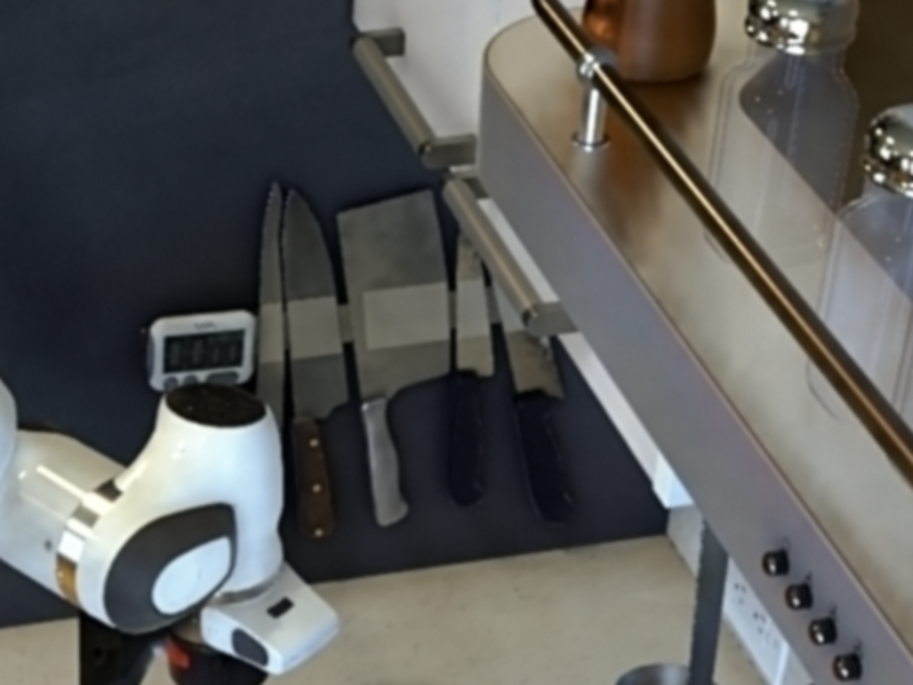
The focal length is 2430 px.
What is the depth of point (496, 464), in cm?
201.5
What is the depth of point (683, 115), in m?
0.939
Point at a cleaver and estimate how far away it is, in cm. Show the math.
Position in the image: (376, 257)
Opposite edges: (356, 362), (449, 352)
Span in pixels = √((449 − 356)² + (362 − 352)²) = 94 px
Actual span ≈ 7.6 cm
Distance = focal length × actual span ÷ span in pixels = 2430 × 7.6 ÷ 94 = 196.5 cm
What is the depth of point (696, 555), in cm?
204.3
